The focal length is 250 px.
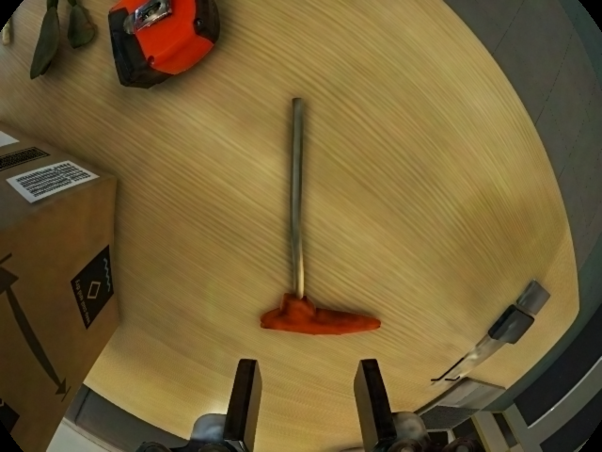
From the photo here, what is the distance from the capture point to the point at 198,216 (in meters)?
0.20

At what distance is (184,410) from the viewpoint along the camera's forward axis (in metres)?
0.34

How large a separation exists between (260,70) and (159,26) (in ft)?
0.26

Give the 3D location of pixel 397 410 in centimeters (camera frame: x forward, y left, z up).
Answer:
(34.7, -18.0, -34.4)

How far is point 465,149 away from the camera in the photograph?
17.7cm

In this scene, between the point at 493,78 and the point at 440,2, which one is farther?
the point at 493,78

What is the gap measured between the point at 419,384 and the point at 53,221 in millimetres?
492

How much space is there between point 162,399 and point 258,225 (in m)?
0.41

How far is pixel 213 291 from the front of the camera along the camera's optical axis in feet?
0.74

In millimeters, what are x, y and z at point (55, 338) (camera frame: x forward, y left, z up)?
(115, 203, -93)

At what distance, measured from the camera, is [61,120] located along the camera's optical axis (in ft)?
0.49

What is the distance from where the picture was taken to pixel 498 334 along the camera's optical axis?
0.858 feet

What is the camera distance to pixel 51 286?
0.11 metres

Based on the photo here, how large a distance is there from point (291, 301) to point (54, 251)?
20.5 centimetres

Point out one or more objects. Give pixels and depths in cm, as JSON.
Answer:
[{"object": "laptop", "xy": [460, 399], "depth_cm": 34.5}, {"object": "phone", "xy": [515, 324], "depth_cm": 25.9}]

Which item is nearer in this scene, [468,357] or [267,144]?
[267,144]

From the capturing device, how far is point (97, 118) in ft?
0.51

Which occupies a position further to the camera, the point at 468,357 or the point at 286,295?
the point at 468,357
